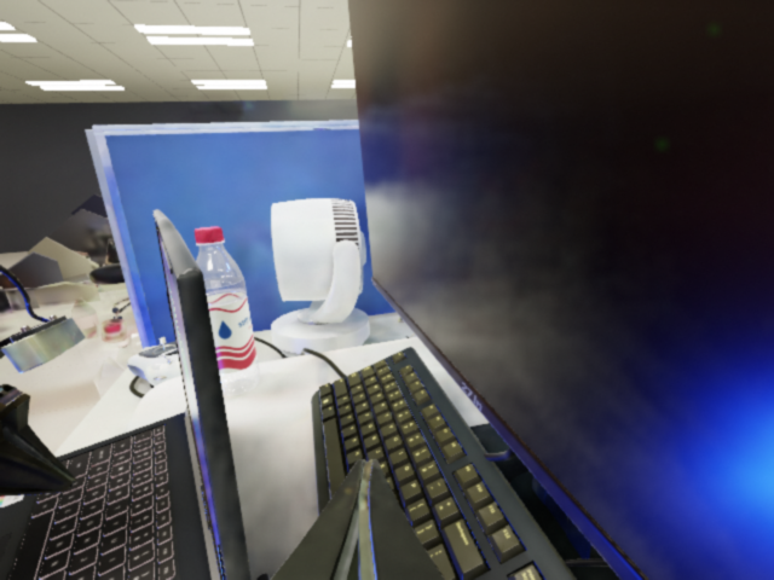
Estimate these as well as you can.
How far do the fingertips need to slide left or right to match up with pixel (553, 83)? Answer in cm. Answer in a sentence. Measured sideways from the fingers, the position of pixel (553, 83) is 6.5 centimetres right.
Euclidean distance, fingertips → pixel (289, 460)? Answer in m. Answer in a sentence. The distance separating pixel (289, 460) from the fingertips is 0.334 metres.
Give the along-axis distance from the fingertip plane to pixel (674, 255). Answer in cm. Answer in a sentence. In the pointing direction, the distance still to close between the jaws and pixel (674, 255) is 1.5 centimetres.
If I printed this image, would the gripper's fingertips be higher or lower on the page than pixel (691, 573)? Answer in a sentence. In the image, the gripper's fingertips appear higher than pixel (691, 573).
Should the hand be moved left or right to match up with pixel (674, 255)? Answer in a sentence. Horizontally, pixel (674, 255) is offset from the gripper to the right.
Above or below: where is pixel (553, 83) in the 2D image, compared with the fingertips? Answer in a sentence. In the 2D image, pixel (553, 83) is above the fingertips.
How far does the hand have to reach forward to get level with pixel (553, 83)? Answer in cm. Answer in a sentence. Only counting the approach direction, pixel (553, 83) is forward of the fingertip plane by 6.3 centimetres.
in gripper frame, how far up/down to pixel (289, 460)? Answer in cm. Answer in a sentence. The up/down offset of pixel (289, 460) from the tool axis, in the gripper's own frame, is 19.6 centimetres down.
